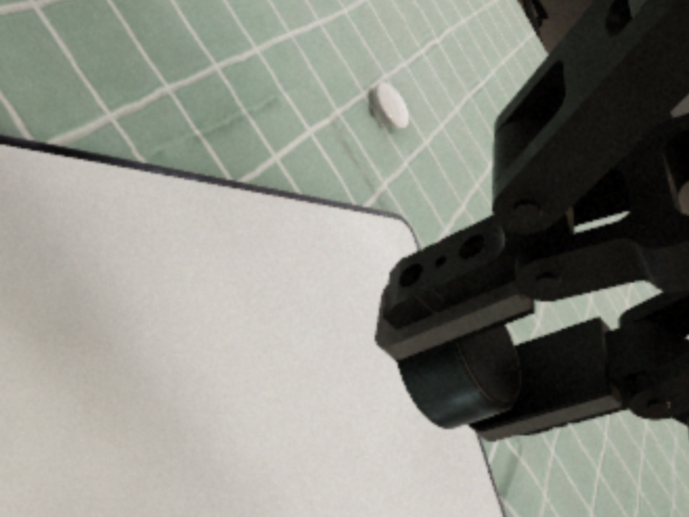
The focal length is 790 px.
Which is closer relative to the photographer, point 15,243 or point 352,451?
point 15,243

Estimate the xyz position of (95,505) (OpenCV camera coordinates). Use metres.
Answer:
(-0.069, 0.068, 0.217)

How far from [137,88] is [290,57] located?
119 millimetres

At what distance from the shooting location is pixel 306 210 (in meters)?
0.354

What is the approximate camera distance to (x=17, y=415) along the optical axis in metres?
0.210

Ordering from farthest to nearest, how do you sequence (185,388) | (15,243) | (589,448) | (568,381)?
(589,448), (185,388), (15,243), (568,381)

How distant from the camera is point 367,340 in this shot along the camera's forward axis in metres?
0.351

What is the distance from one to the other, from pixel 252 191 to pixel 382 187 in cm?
11.6

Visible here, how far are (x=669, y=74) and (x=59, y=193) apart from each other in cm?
19.2

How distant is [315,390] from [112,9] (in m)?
0.171

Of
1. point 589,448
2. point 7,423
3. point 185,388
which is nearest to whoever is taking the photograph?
point 7,423

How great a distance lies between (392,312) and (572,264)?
4.2cm

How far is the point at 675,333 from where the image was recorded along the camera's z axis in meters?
0.184

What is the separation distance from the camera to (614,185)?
0.158m

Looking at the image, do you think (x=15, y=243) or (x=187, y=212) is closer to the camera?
(x=15, y=243)

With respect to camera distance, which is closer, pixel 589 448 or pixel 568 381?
pixel 568 381

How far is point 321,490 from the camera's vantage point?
11.39 inches

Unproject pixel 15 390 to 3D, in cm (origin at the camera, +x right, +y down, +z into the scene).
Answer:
(-8.9, 3.6, 21.2)

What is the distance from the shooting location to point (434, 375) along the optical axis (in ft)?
0.582

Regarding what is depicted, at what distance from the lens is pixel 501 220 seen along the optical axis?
0.468 feet

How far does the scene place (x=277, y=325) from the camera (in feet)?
1.007

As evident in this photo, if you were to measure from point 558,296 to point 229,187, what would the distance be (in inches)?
7.44

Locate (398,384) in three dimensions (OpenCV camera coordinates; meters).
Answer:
(0.024, 0.057, 0.356)
